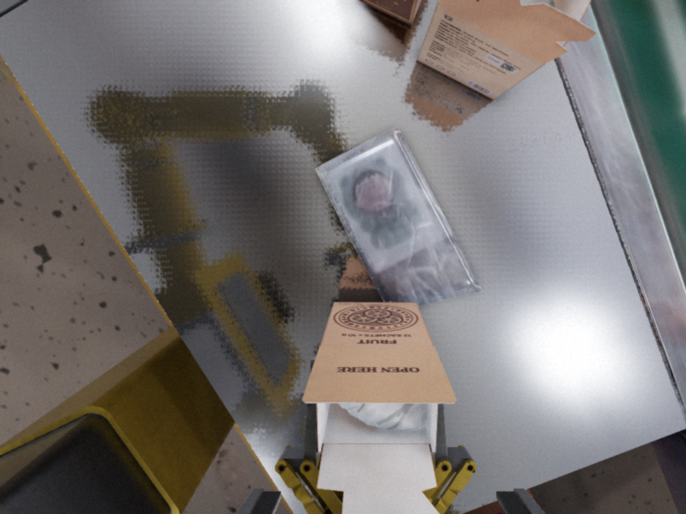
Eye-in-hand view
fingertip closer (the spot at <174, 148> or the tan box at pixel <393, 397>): The tan box at pixel <393, 397>
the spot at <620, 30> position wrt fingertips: Right: 0.196 metres, up: 0.303 metres, forward: 0.142 metres
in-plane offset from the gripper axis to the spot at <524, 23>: Right: 0.069 metres, up: 0.226 metres
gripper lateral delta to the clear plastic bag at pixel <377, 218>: Left: 0.003 metres
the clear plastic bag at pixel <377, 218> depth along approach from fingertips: 0.169 metres
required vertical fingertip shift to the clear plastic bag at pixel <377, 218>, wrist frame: Up: 0.154 metres
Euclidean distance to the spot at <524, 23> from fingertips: 0.237 metres
